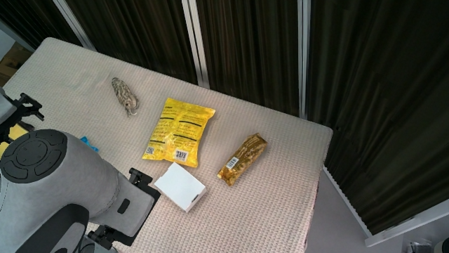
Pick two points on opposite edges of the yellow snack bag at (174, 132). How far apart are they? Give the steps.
Actual size ~ 15.8 cm
Edges: (155, 126), (199, 141)
Size in pixels = sqrt((199 - 155)**2 + (141 - 126)**2) = 46 px
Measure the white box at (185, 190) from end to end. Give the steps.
Actual size ~ 13.0 cm
Edges: (164, 173), (197, 200)
Size in pixels = sqrt((197 - 164)**2 + (200 - 173)**2) = 43 px
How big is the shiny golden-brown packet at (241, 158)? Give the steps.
Actual size ~ 18.3 cm
Edges: (223, 180), (261, 137)
Size in pixels = sqrt((261 - 223)**2 + (180 - 137)**2) = 57 px
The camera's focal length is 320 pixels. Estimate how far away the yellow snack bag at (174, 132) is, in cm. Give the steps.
Distance from the camera = focal length * actual size / size in pixels = 320 * 15.8 / 46 = 109.9 cm
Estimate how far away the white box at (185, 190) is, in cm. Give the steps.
Distance from the camera = focal length * actual size / size in pixels = 320 * 13.0 / 43 = 96.7 cm
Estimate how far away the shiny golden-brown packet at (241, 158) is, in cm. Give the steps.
Distance from the camera = focal length * actual size / size in pixels = 320 * 18.3 / 57 = 102.7 cm
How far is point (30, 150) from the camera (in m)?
0.346
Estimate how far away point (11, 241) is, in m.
0.332
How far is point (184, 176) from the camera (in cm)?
96.0
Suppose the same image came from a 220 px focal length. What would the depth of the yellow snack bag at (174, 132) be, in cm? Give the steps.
Distance from the camera = focal length * actual size / size in pixels = 220 * 15.8 / 46 = 75.6 cm
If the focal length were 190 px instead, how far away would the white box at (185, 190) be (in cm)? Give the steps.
Distance from the camera = focal length * actual size / size in pixels = 190 * 13.0 / 43 = 57.4 cm
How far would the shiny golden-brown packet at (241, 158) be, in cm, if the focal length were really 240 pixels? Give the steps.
Distance from the camera = focal length * actual size / size in pixels = 240 * 18.3 / 57 = 77.1 cm
